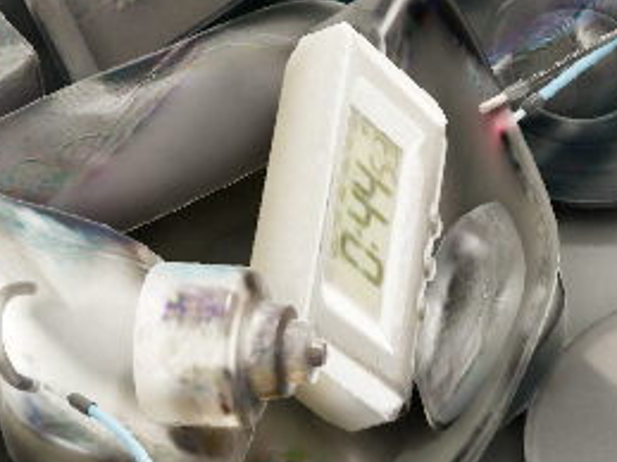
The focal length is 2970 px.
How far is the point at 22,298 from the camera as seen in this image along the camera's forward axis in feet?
2.571

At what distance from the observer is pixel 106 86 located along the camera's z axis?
2.832ft

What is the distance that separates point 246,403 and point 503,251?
0.112 metres

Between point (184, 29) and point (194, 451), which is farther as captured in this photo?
point (184, 29)

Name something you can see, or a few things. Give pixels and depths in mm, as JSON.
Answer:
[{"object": "digital clock", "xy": [320, 213], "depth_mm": 797}]

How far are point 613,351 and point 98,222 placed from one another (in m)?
0.150

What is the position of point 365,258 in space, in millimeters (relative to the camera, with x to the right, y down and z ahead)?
(16, 7, 814)

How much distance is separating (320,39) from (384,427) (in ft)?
0.362

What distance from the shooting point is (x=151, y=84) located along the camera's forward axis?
33.87 inches

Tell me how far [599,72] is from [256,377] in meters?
0.189

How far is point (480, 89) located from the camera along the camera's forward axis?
86.5cm

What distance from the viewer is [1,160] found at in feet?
2.751

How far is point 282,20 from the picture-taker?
2.891 feet

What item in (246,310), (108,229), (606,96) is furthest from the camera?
(606,96)

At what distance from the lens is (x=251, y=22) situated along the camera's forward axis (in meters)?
0.883

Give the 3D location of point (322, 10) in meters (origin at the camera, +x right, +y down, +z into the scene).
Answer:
(0.004, -0.066, 0.887)

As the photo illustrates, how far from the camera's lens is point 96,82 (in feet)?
2.841
